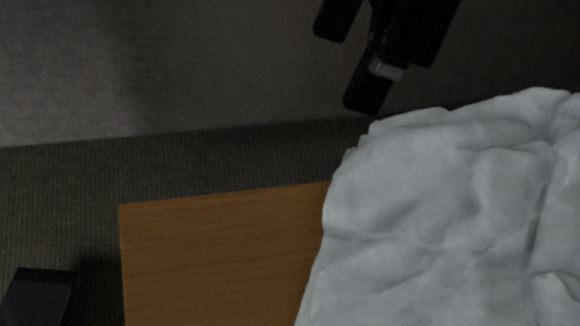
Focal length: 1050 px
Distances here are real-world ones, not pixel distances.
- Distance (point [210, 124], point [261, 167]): 0.13m
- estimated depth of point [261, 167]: 1.41m
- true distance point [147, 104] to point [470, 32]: 0.40m
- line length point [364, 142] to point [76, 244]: 0.95m
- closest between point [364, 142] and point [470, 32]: point [364, 142]
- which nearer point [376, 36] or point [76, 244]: point [376, 36]
